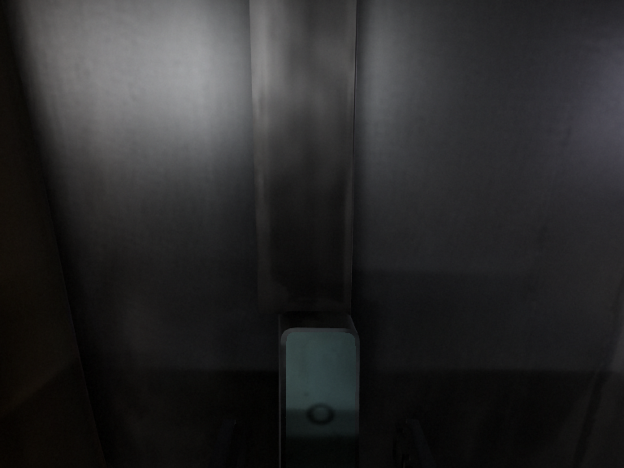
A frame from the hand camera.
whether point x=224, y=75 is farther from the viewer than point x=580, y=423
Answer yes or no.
no
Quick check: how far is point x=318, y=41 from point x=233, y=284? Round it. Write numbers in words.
three inches
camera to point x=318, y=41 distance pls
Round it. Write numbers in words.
four inches
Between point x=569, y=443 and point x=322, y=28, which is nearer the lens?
point x=322, y=28
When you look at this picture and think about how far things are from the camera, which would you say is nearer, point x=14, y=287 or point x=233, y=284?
point x=14, y=287
